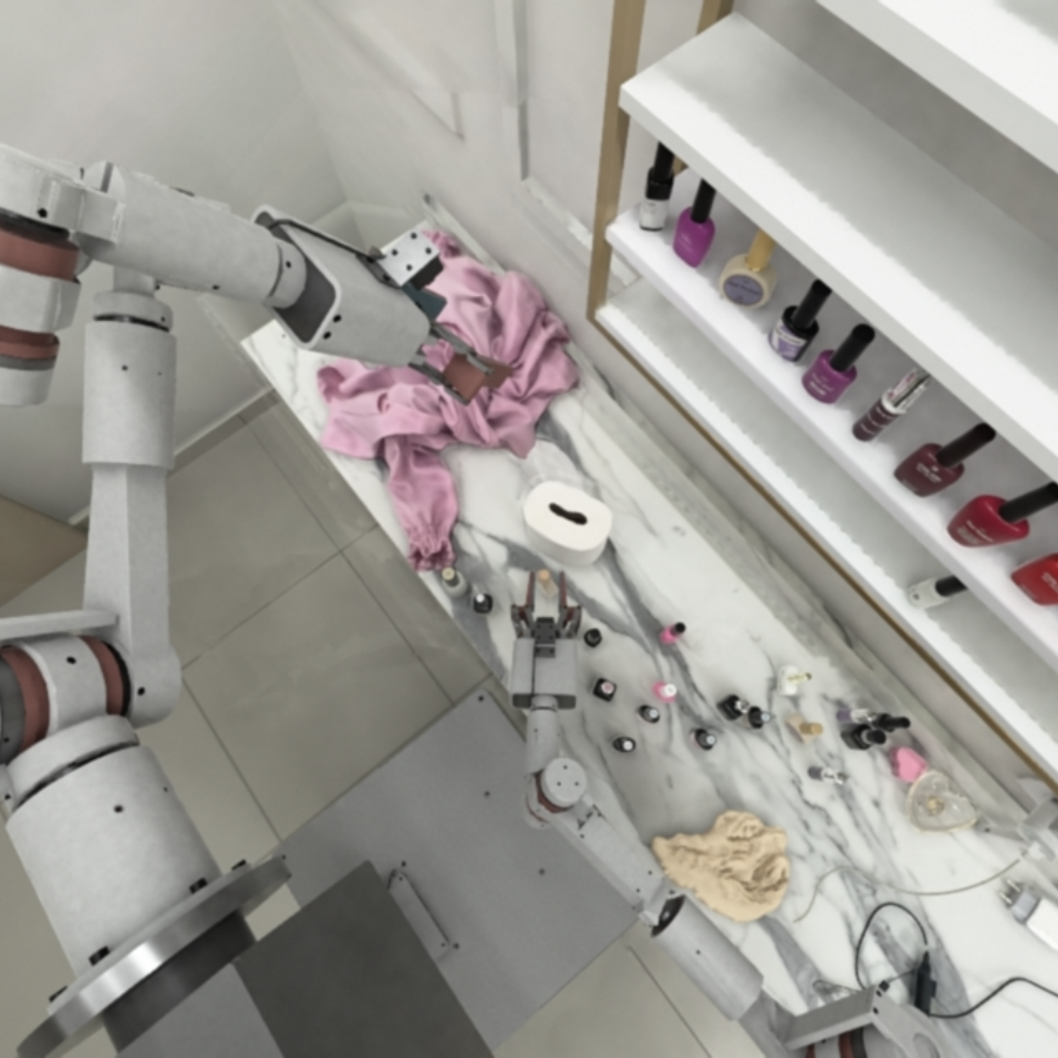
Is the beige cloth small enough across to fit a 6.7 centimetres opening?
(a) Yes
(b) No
b
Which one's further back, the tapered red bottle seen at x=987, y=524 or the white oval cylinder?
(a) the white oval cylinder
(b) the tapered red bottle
a
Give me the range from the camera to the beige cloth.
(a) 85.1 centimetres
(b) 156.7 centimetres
a
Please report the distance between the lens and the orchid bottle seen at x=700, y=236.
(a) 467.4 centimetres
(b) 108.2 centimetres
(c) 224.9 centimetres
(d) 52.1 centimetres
d
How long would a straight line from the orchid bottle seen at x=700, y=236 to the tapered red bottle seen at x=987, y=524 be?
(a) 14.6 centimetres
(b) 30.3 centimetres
b
